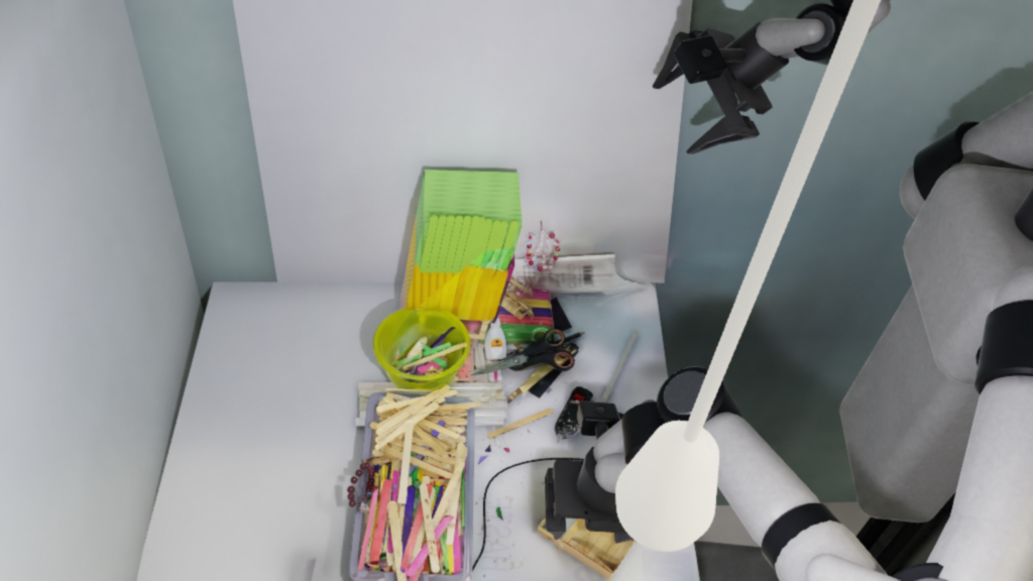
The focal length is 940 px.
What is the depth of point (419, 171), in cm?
128.5
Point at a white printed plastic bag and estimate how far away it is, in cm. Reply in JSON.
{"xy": [581, 280], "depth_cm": 142.9}
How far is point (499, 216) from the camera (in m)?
1.205
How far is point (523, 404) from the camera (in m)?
1.319
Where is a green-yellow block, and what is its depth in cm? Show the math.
Position in the image: (462, 270)
Opposite edges: (410, 244), (514, 263)
Apparent size = √((514 − 410)² + (263 − 244)²) = 106 px
Actual size ≈ 15.0 cm
Depth = focal length × actual size / apparent size = 940 × 15.0 / 106 = 133.0 cm
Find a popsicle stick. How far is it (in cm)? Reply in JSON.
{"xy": [402, 574], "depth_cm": 106.1}
